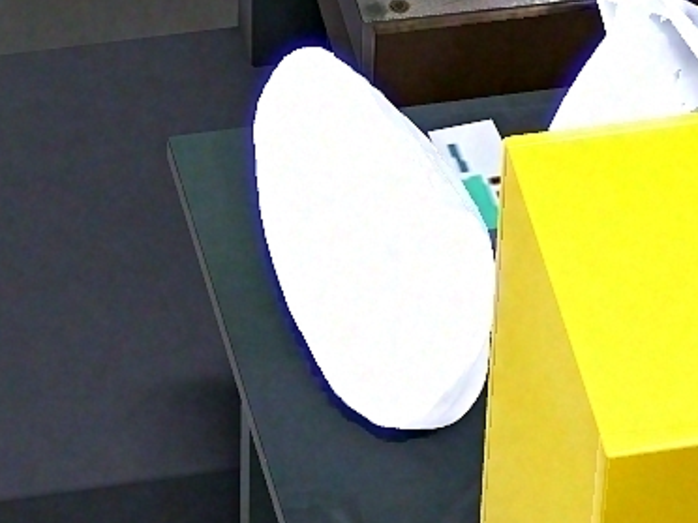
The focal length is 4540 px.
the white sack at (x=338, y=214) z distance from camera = 2.79 meters
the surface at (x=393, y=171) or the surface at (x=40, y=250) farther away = The surface at (x=40, y=250)
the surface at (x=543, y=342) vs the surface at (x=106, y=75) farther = The surface at (x=106, y=75)
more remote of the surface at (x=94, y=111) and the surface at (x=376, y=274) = The surface at (x=94, y=111)
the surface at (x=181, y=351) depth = 3.26 meters
